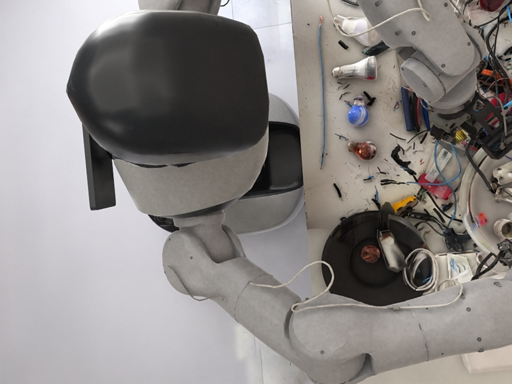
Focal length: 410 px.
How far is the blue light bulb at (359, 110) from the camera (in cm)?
100.4
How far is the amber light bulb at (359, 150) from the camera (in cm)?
93.7
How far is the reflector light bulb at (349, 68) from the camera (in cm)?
96.6
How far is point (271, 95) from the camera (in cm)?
167.4
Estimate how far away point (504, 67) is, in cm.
92.2
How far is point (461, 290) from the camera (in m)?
0.543
